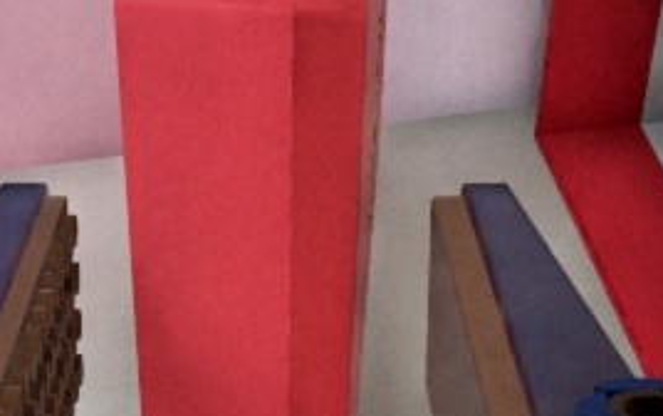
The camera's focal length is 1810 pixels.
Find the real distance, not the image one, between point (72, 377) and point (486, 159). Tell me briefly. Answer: Approximately 12.4 centimeters.
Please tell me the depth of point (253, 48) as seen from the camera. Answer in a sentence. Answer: The camera is 15.9 centimeters from point (253, 48).
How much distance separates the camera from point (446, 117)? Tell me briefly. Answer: About 29.0 centimeters from the camera.
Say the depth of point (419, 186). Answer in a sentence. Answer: Point (419, 186) sits about 27.7 centimeters away.
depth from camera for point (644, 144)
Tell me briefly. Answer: Around 28.4 centimeters.
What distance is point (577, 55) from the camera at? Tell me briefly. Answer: Roughly 27.6 centimeters from the viewpoint.
